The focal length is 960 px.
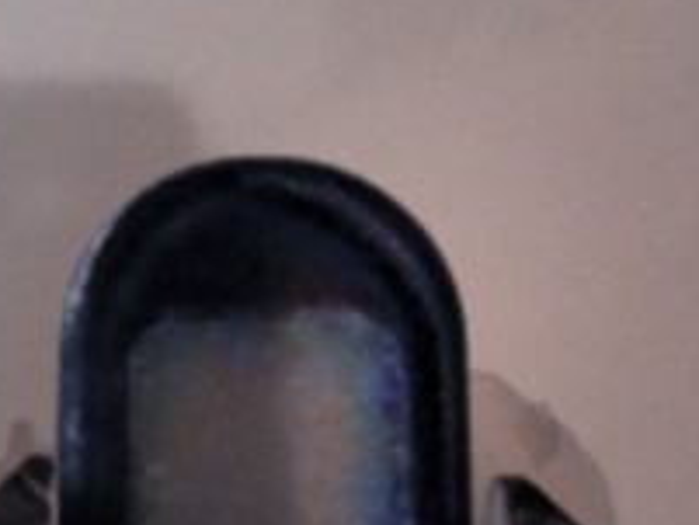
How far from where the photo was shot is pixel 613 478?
231 mm

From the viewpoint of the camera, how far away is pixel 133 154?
0.22 m

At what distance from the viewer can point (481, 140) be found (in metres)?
0.23

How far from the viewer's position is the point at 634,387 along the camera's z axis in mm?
232

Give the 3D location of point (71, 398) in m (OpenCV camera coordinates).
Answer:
(-0.024, 0.011, 0.080)

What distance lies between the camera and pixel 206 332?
8.0cm

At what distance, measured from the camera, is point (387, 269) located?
83 millimetres

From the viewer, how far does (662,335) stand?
23.3cm

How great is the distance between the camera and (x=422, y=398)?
0.08 metres

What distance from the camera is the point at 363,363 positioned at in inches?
3.21
